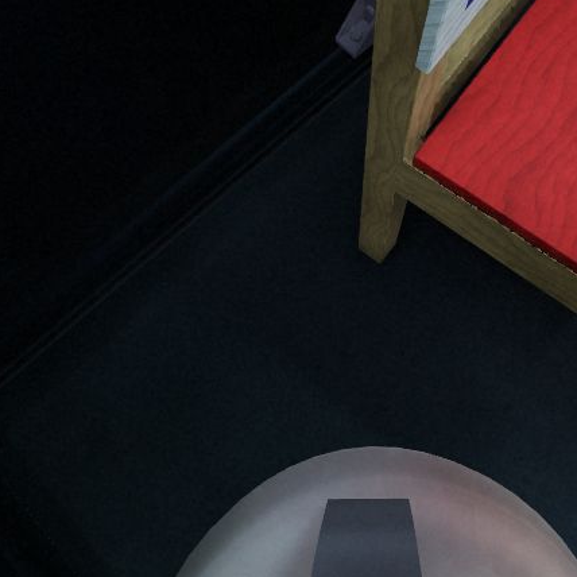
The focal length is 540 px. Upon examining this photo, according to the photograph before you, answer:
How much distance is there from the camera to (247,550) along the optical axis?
12.6cm

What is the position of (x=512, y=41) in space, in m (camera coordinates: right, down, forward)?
(0.092, -0.101, 0.215)

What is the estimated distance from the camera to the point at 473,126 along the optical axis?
0.21m

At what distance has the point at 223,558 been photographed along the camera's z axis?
5.08 inches

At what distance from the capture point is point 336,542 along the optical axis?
10.1 cm

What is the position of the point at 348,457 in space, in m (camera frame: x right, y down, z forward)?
(0.017, 0.047, 0.148)

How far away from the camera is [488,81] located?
21.1 centimetres

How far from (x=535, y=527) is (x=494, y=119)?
0.494ft

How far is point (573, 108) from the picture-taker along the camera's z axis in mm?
204

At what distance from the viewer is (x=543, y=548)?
0.398 feet

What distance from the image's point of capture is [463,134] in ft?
0.68

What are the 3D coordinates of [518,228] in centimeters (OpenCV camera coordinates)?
(8.8, -2.3, 19.7)

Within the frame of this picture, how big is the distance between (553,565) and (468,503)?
0.075ft

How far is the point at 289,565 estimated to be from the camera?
117mm

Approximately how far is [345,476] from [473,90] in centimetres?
15.9
